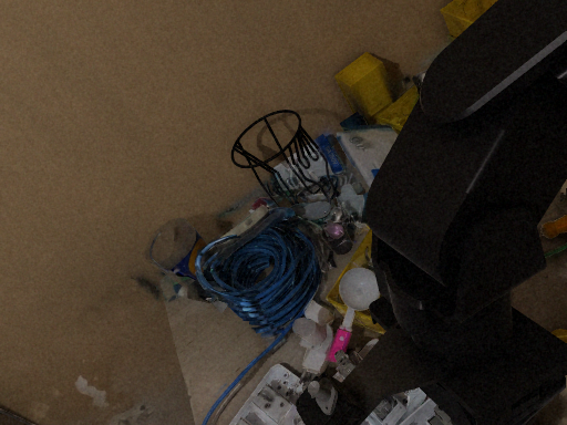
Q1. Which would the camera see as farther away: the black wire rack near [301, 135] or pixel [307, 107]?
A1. pixel [307, 107]

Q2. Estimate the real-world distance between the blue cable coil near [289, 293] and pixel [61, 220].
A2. 339 millimeters

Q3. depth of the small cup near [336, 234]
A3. 607 millimeters

